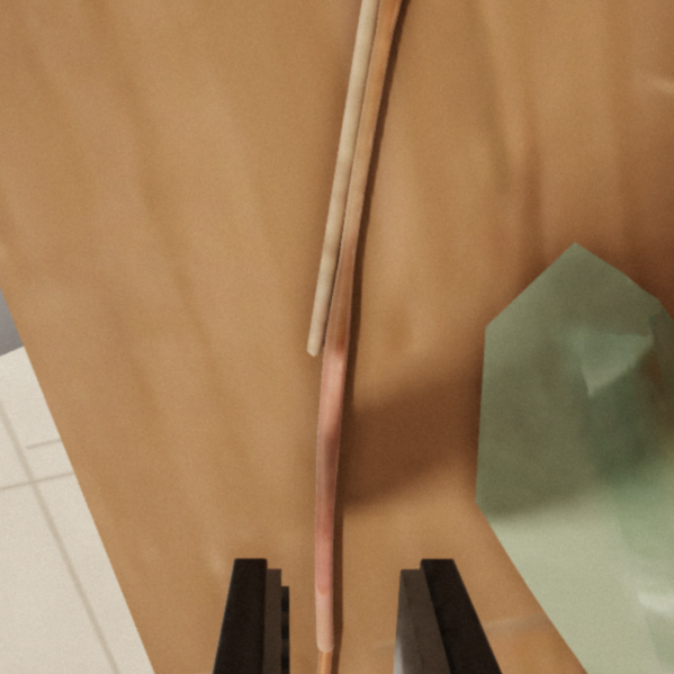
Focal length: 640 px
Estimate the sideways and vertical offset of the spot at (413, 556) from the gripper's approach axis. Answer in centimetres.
1.5 cm to the right and 1.2 cm down.

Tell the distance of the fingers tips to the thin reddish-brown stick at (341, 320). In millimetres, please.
44 mm.

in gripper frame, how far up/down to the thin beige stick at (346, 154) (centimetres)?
6.3 cm up.

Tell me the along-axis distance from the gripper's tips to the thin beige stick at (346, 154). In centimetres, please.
2.4 cm.

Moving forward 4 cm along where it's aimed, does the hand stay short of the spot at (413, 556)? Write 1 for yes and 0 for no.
0

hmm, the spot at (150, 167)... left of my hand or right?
Left.

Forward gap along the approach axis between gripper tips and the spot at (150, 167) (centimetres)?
2.7 cm.

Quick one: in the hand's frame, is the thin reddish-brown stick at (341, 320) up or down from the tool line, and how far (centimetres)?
3.7 cm up.

